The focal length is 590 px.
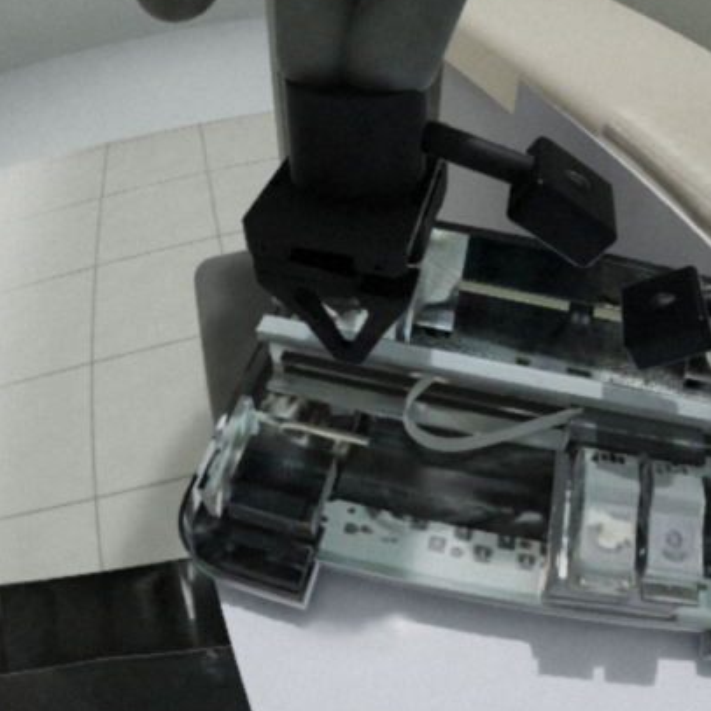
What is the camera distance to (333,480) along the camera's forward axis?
376mm

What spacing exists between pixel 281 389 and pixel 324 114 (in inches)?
8.23

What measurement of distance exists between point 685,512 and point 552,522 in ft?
0.251

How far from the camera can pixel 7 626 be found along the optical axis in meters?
0.375

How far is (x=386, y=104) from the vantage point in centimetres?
19.0

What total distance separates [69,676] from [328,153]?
0.344 metres

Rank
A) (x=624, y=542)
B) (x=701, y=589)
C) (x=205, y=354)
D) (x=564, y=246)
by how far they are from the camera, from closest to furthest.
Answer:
(x=564, y=246) < (x=624, y=542) < (x=701, y=589) < (x=205, y=354)

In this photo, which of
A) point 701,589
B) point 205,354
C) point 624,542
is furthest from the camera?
point 205,354

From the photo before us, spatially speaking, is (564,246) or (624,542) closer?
(564,246)

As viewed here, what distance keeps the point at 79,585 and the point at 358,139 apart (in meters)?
0.392

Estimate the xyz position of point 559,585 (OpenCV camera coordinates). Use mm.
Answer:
(101, 118, 269)

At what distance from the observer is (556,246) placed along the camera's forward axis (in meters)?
0.216

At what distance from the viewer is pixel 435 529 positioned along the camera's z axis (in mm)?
323

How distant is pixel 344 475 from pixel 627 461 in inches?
6.57

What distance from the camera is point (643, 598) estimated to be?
0.245 metres

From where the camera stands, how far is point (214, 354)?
842 mm

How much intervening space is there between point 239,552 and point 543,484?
190 mm

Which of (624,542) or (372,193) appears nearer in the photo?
(372,193)

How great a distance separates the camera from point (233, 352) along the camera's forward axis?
83.7cm

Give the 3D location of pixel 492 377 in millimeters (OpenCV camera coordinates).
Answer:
(74, 12, 310)

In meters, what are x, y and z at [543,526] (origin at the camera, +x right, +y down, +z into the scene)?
(0.110, 0.102, 0.325)

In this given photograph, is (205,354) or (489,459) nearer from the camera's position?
(489,459)

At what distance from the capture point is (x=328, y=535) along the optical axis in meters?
0.322
